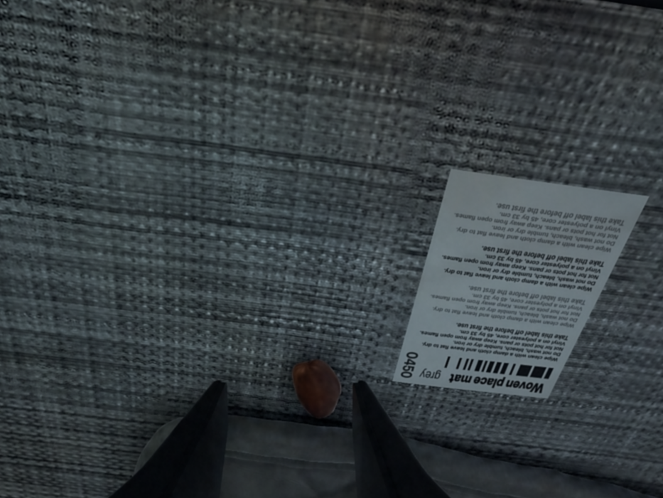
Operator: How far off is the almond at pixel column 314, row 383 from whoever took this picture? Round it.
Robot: 4 in
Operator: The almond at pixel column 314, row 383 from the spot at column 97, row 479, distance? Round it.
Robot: 4 in
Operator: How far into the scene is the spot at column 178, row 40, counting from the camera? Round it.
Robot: 3 in
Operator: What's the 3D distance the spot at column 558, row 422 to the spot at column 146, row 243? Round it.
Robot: 5 in
